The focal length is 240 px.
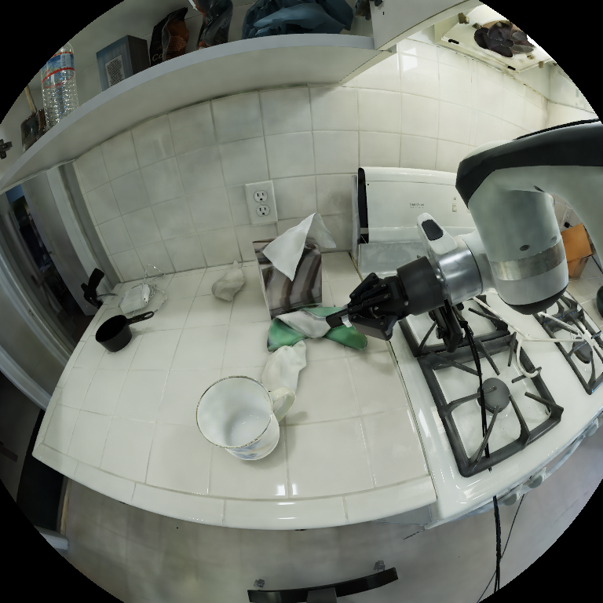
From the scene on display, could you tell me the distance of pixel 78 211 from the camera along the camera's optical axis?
0.487 metres

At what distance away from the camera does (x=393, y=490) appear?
228 mm

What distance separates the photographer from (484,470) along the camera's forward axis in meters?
0.214

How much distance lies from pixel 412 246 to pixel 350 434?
47.7cm

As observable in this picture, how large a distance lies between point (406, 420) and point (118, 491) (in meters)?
0.467

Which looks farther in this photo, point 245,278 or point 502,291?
point 245,278

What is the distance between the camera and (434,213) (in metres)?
0.473

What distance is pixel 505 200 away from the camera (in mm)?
142

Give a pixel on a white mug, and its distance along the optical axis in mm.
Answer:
[239,426], 313 mm

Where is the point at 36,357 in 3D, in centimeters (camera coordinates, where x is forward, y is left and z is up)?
(77.3, 157.9, -33.4)

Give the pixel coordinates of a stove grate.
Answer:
(462, 353)

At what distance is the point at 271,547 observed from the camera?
0.670 m

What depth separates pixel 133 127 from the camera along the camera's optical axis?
380 mm

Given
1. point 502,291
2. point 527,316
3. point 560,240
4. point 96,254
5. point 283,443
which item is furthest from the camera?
point 96,254

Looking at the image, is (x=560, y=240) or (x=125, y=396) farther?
(x=125, y=396)

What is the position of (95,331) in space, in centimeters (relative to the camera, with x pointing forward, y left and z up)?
(49.6, 57.5, -8.4)

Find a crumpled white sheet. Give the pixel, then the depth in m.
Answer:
(286, 261), 0.379 m

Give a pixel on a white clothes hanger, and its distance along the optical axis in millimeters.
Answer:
(527,336), 342 millimeters

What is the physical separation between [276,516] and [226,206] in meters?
0.636

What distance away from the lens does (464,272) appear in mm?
245

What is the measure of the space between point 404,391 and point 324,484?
0.192m
